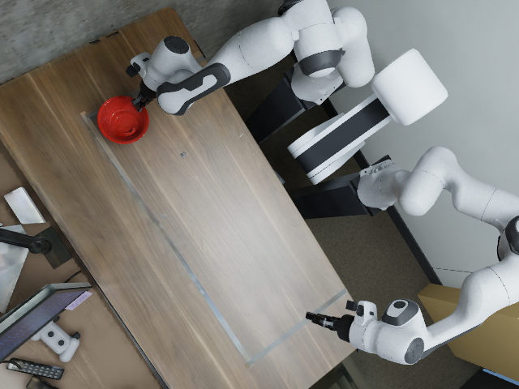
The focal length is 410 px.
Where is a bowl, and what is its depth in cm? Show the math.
Location: (118, 120)
Endpoints: (105, 102), (140, 137)
Span in pixels = √((140 − 105)² + (137 − 102)²) = 49 px
True span ≈ 16.2 cm
Depth = focal length × true span / span in pixels = 410 × 16.2 / 49 = 135.6 cm
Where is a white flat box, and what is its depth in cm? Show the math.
Location: (18, 197)
Endpoints: (13, 190), (34, 223)
Span in pixels = √((34 − 13)² + (223 − 190)²) = 39 px
True span ≈ 12.7 cm
Depth = focal length × true span / span in pixels = 410 × 12.7 / 39 = 133.5 cm
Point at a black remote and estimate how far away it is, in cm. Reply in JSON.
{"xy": [44, 370], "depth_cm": 133.6}
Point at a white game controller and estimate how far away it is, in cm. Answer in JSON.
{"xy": [66, 344], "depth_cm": 134.2}
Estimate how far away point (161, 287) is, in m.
1.423
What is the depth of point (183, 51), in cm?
113.0
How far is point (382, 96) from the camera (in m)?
1.411
